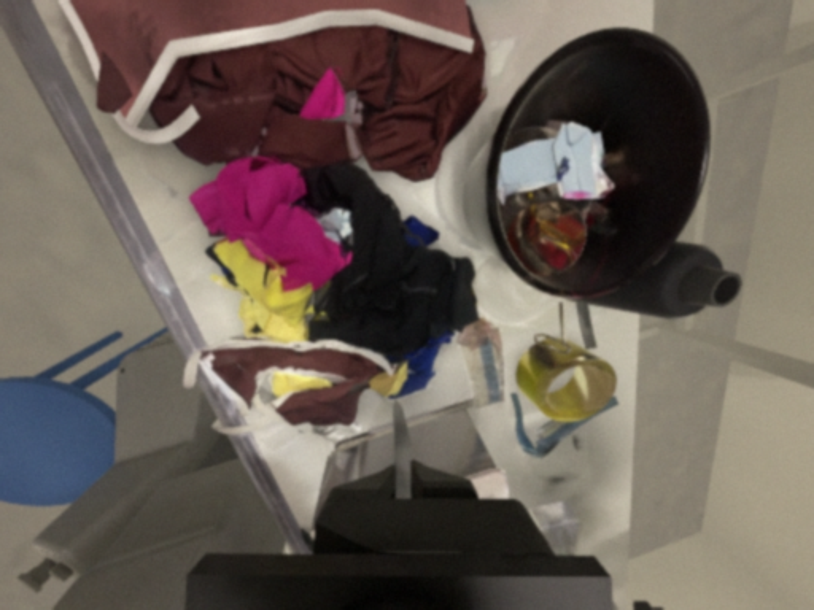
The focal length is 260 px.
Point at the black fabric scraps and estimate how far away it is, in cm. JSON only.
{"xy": [393, 316], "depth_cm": 22.0}
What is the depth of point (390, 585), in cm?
6.2
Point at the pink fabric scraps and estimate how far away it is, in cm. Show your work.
Pixel: (267, 188)
Endpoints: (227, 164), (304, 281)
Size in the image = sqrt((304 - 227)^2 + (281 - 164)^2) = 140 px
Actual size: about 10.7 cm
Distance from the camera = focal length * actual size / size in the image = 260 * 10.7 / 140 = 19.9 cm
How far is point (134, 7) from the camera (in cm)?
17.2
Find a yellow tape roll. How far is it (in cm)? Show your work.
Pixel: (533, 364)
Endpoints: (545, 414), (583, 348)
Size in the image = sqrt((583 - 545)^2 + (414 - 348)^2) = 76 px
Actual size: about 9.0 cm
Distance from the camera = focal length * actual size / size in the image = 260 * 9.0 / 76 = 30.8 cm
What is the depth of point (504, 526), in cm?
7.8
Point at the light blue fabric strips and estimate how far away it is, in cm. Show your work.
Pixel: (515, 173)
Endpoints: (518, 148), (534, 188)
Size in the image = sqrt((534 - 518)^2 + (188 - 148)^2) = 43 px
Actual size: about 3.4 cm
Distance from the camera = focal length * actual size / size in the image = 260 * 3.4 / 43 = 20.6 cm
